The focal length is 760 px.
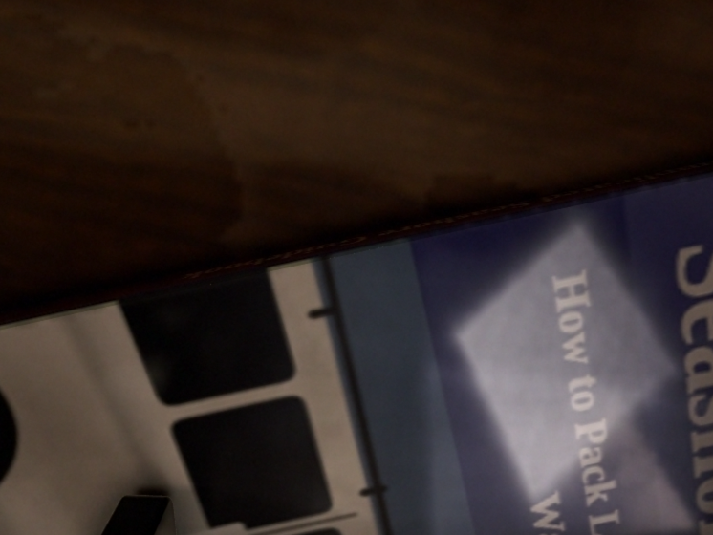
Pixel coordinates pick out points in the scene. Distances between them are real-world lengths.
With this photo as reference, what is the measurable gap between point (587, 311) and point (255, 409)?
48 mm

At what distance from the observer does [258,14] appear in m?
0.09

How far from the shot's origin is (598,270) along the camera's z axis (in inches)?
3.90

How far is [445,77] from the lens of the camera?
96 millimetres

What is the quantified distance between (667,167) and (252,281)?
0.190 ft

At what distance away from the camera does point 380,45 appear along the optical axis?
94 mm

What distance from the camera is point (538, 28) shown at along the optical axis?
0.09m

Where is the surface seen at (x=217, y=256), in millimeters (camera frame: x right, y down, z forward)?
(-20, -2, 109)

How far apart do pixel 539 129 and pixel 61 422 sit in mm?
76

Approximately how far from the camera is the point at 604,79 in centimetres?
9.6

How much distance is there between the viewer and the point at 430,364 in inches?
4.12

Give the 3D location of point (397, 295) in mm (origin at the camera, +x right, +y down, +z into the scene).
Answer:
(5, 4, 101)

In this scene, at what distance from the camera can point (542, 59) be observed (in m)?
0.10

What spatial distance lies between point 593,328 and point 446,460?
29 mm

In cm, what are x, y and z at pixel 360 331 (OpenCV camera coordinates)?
(0.1, 0.9, 10.3)

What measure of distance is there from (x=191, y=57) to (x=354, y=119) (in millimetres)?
22

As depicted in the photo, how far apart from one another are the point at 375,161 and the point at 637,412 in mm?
52

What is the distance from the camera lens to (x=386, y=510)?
11.4cm
